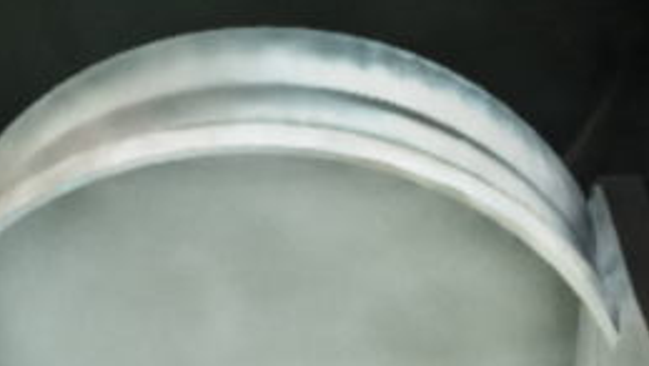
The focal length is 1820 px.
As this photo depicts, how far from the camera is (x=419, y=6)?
0.156 meters

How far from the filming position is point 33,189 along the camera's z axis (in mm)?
94

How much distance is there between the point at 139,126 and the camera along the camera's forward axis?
0.319 feet

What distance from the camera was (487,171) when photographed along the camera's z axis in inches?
3.89

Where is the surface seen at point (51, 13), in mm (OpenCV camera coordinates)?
(-23, -15, 156)

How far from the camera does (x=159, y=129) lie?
0.096m

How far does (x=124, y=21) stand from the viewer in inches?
6.15

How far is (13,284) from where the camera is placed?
113 mm

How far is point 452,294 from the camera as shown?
0.113m

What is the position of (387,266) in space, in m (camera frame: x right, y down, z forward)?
(0.004, 0.005, 0.112)

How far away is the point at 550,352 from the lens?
116 millimetres
